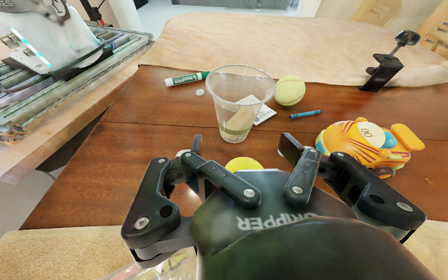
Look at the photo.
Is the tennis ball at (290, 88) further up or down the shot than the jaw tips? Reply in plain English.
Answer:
In the shot, the tennis ball at (290, 88) appears further up.
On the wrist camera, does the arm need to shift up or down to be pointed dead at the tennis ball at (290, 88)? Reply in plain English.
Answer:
Up from the camera's view.
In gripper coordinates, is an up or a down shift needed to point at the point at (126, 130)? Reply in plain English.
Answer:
In the end effector's frame, pointing straight at the point at (126, 130) requires the gripper to move down.
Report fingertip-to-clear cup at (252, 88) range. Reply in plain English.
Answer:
About 10.8 centimeters straight-line.
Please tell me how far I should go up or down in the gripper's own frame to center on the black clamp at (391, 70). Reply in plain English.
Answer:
6.4 centimeters up.
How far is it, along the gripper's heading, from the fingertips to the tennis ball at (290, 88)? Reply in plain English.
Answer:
About 14.3 centimeters.
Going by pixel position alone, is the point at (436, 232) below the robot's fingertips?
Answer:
Yes.
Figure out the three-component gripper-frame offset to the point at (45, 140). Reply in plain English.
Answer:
Shift 37.5 centimeters left, 6.2 centimeters down and 13.5 centimeters forward.
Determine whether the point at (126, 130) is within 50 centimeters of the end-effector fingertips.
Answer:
Yes.
